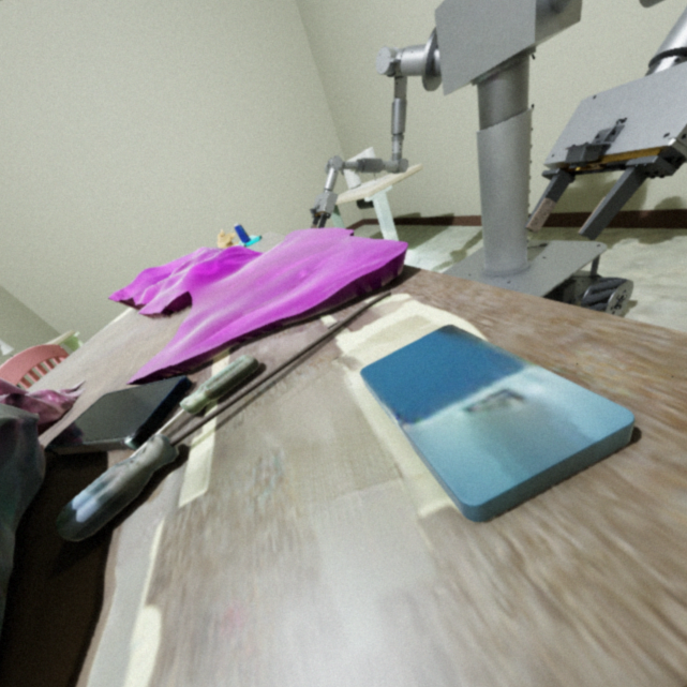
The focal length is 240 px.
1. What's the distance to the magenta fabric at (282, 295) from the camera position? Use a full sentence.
Relative to the camera, the magenta fabric at (282, 295) sits at a depth of 360 millimetres.
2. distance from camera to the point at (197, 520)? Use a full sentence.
In this image, the depth of the point at (197, 520) is roughly 142 millimetres.
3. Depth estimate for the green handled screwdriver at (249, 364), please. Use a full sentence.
From the viewpoint of this photo, the green handled screwdriver at (249, 364) is 231 millimetres away.
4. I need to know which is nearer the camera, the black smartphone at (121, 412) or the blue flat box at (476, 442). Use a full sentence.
Looking at the black smartphone at (121, 412) and the blue flat box at (476, 442), the camera sits closer to the blue flat box.
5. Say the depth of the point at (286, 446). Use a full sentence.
The point at (286, 446) appears at a camera distance of 161 millimetres.
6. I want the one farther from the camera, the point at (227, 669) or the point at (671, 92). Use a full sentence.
For the point at (227, 669) versus the point at (671, 92), the deeper object is the point at (671, 92).
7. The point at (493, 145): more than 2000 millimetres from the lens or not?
nope
